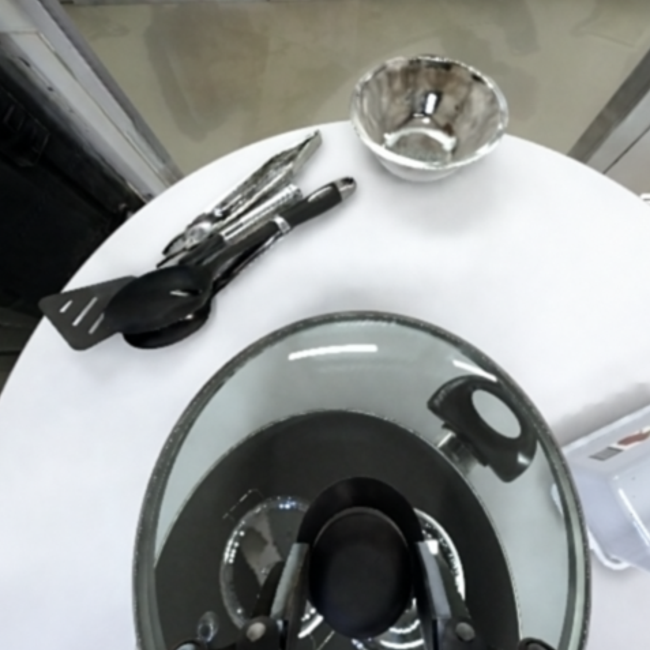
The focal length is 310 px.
the kitchen utensils at 76,335 depth from viewpoint	36.4 centimeters
the steel spoon at 200,222 camera range	41.7 centimeters
lens-to-white rectangular container at 601,432 distance	29.3 centimeters
the steel bowl at 462,115 z distance from camera	40.0 centimeters
